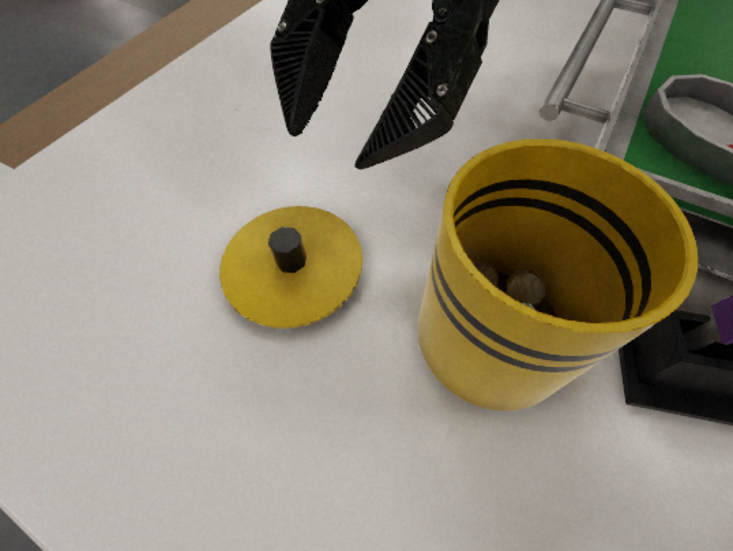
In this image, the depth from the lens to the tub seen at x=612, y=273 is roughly 174 mm.
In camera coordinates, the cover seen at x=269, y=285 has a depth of 236 mm.
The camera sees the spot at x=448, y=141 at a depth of 309 mm.
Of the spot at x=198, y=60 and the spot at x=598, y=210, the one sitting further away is the spot at x=198, y=60.
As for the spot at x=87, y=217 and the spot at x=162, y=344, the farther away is the spot at x=87, y=217.
